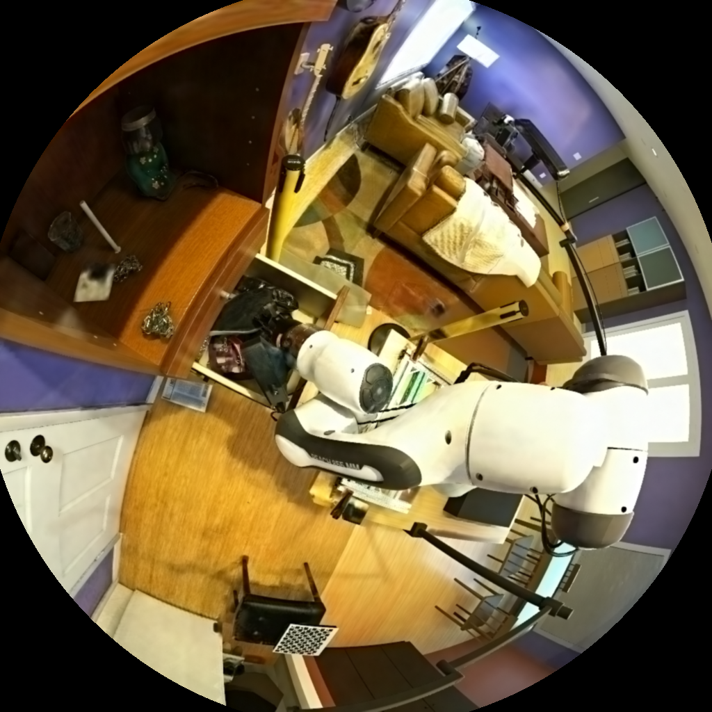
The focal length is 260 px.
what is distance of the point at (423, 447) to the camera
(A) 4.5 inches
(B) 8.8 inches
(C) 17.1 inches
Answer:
B
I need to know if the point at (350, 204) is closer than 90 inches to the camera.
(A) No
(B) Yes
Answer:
B
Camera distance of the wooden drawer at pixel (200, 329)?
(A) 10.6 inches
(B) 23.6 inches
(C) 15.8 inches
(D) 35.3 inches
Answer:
C
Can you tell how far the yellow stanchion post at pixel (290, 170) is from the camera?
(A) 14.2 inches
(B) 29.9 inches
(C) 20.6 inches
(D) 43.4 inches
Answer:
C
